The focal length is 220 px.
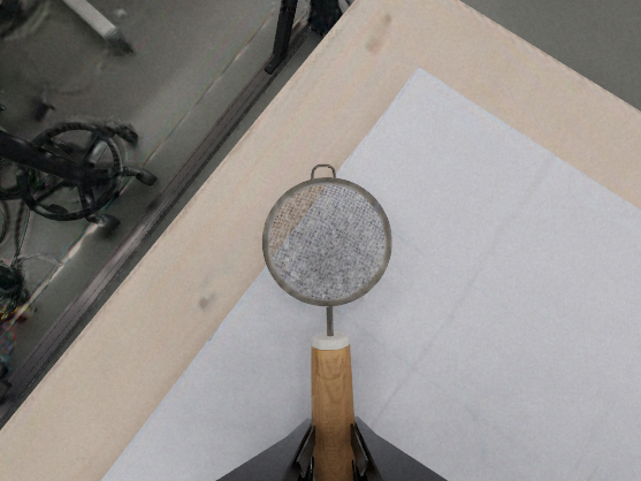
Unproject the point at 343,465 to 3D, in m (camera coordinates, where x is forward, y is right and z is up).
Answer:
(0.101, 0.013, -0.108)

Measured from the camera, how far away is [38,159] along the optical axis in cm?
68.8

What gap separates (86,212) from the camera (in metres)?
0.75

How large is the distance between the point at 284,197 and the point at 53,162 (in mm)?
974

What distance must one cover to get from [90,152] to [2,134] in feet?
0.62

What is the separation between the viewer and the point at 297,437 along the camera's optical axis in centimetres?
9.2

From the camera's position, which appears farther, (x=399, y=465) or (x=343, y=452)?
(x=343, y=452)

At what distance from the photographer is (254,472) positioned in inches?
2.59

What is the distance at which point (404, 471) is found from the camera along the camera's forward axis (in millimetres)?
62

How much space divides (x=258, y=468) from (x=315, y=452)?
5.4 centimetres

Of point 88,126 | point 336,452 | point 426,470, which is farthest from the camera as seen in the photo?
point 88,126

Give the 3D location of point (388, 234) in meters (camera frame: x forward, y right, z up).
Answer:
(0.116, 0.039, 0.004)

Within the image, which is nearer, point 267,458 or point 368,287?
point 267,458

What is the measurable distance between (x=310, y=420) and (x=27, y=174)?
118.7 centimetres

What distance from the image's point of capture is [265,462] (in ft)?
0.24

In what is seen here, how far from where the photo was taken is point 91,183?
32.29 inches

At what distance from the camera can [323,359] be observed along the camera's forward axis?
0.11 m
